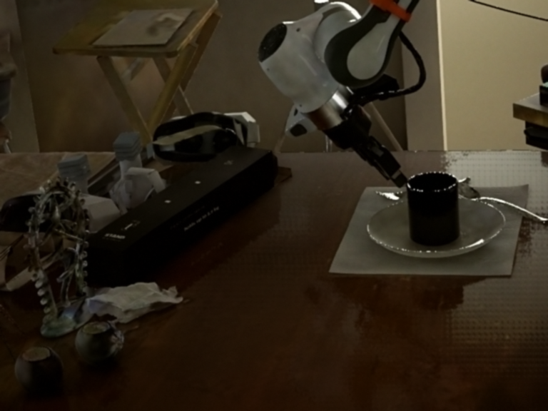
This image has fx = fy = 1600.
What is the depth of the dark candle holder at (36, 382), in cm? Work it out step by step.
Real span: about 6.6 cm
Opposite edges: (15, 370), (63, 370)
Span in the image = 63 - 15 = 48 px
Distance = focal length * real span / span in the image = 1600 * 6.6 / 48 = 220.0 cm
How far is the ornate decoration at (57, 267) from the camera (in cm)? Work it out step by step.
Real span: about 22.3 cm
Opposite edges: (54, 185), (61, 335)
Span in the image = sqrt((61 - 54)^2 + (335 - 185)^2) = 150 px
Distance = focal length * real span / span in the image = 1600 * 22.3 / 150 = 237.9 cm
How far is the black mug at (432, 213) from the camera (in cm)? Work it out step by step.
Real span: about 12.2 cm
Opposite edges: (431, 172), (434, 246)
Span in the image = sqrt((434 - 431)^2 + (246 - 172)^2) = 74 px
Distance = focal length * real span / span in the image = 1600 * 12.2 / 74 = 263.8 cm
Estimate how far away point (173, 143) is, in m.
2.807
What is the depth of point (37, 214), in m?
2.304
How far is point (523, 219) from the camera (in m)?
2.611
